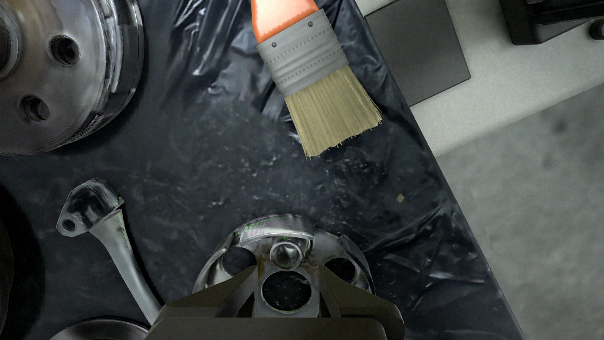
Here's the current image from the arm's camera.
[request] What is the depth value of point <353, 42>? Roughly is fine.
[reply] 8 inches.
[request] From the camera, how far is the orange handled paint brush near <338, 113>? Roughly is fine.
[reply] 7 inches.
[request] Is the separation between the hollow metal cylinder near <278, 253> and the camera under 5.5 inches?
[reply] No.
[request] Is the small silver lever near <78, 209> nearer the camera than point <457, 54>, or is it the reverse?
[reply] The small silver lever near <78, 209>.
